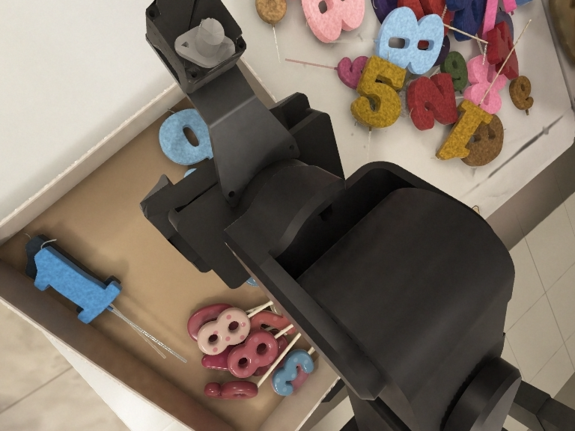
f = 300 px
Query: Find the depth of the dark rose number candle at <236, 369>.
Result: 10.6 inches
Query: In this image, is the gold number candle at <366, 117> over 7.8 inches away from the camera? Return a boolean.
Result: true
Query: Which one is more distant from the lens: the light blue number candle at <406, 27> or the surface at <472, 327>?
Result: the light blue number candle at <406, 27>
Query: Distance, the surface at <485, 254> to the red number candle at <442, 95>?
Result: 12.9 inches
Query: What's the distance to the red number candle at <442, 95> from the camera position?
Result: 14.1 inches
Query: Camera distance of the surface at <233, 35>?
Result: 4.1 inches
